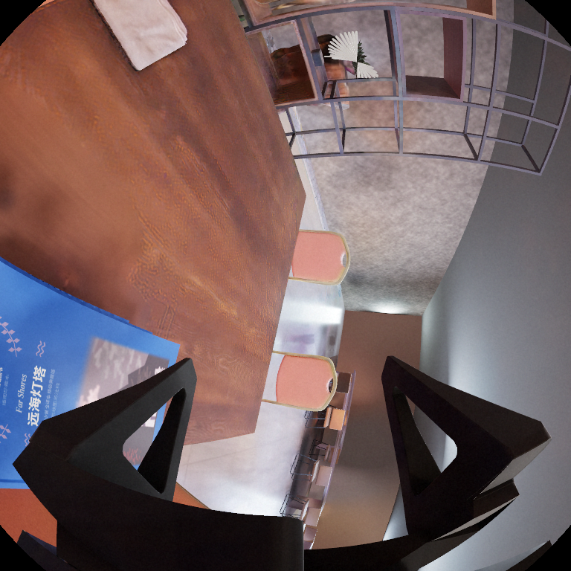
whats the distance gripper tips -> the point at (138,186)
[centimetres]
It's 36.8 centimetres.
You're looking through the wrist camera. How would you move to aim straight at the point at (167,133)? [centimetres]
I'd say 21.3 centimetres to the left and 17.6 centimetres up.
What left-right shift would put the TCP in line with the point at (139,305)? [centimetres]
Around 23.4 centimetres to the left.
What's the depth of the point at (139,305) in this frame? [centimetres]
The camera is 35.7 centimetres from the point at (139,305).
